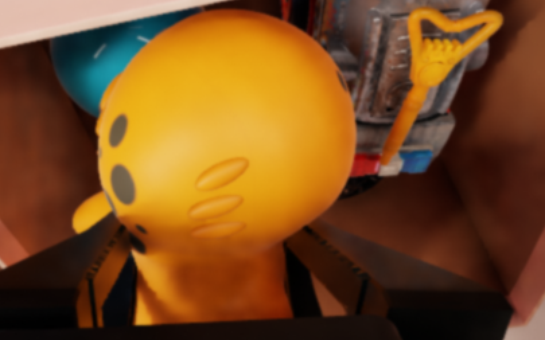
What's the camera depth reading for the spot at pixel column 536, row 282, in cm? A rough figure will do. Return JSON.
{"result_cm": 23}
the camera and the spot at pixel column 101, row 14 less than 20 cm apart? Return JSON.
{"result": true}
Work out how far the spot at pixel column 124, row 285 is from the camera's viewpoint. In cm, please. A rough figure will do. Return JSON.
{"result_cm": 15}
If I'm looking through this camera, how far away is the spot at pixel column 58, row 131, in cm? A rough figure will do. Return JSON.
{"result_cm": 22}
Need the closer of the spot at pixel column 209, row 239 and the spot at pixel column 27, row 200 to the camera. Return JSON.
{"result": "spot at pixel column 209, row 239"}
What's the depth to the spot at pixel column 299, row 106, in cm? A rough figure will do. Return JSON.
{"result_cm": 12}
